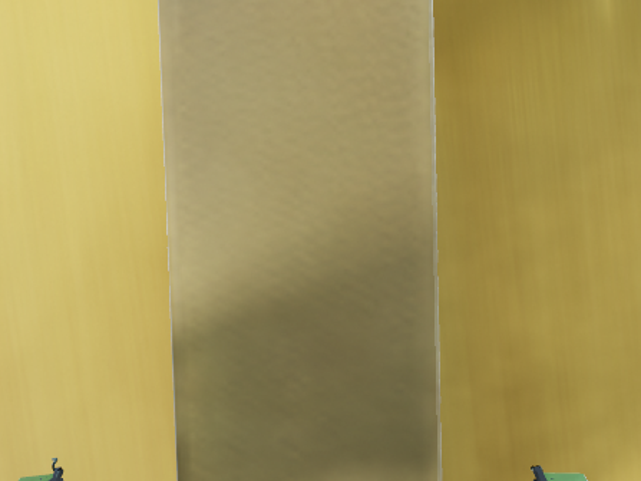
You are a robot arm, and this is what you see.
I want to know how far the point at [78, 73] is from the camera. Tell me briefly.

About 0.253 m.

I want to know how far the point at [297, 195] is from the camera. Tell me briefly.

About 0.143 m.

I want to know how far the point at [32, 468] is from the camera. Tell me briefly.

About 0.260 m.

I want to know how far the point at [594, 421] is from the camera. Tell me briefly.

About 0.272 m.

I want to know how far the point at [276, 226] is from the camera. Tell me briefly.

About 0.143 m.

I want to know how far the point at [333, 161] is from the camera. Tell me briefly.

About 0.143 m.

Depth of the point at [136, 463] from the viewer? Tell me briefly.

Depth: 0.262 m.

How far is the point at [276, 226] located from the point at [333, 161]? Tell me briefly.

Looks like 0.016 m.

